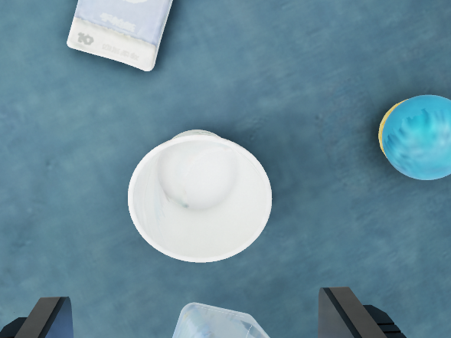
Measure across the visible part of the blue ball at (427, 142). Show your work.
Physical size: about 5.0 cm
Edges: (427, 95), (427, 180)
Apparent size = 180 - 95 = 85 px
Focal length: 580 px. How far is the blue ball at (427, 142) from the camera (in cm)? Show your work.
Distance from the camera = focal length * physical size / apparent size = 580 * 5.0 / 85 = 34.1 cm
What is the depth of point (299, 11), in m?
0.369
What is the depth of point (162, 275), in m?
0.398
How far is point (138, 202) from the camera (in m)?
0.319
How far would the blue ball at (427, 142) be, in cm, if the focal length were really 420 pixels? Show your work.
Distance from the camera = focal length * physical size / apparent size = 420 * 5.0 / 85 = 24.7 cm
